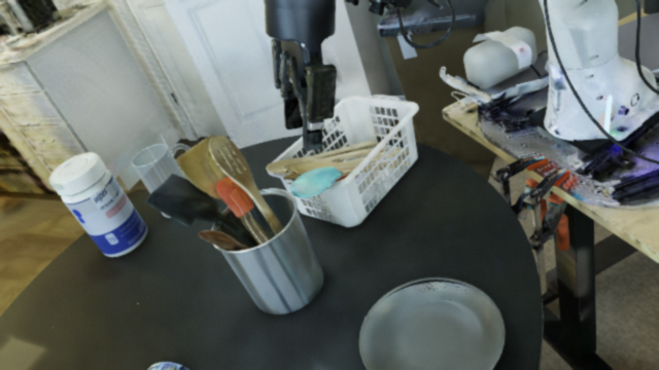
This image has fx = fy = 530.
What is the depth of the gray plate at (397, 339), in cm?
74.4
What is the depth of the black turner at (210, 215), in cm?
85.6
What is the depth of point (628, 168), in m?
0.924
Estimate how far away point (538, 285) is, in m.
0.778
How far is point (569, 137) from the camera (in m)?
0.982
